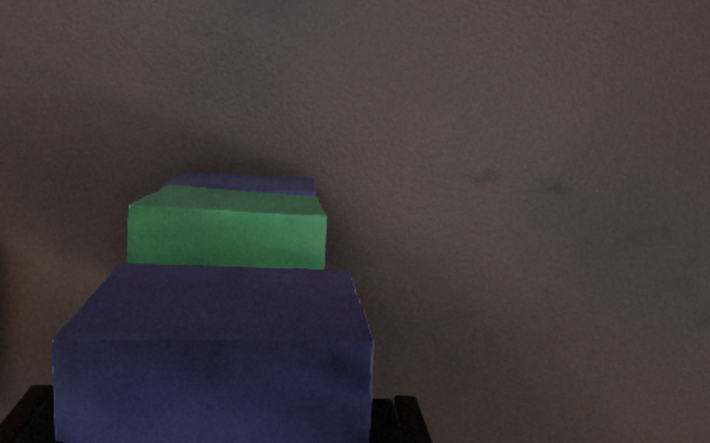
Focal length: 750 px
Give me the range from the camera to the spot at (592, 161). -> Approx. 350 mm
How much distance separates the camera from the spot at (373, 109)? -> Approx. 338 mm
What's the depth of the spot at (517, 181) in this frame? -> Approx. 348 mm
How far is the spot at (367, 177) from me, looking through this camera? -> Approx. 343 mm
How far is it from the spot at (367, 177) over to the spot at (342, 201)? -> Approx. 16 mm
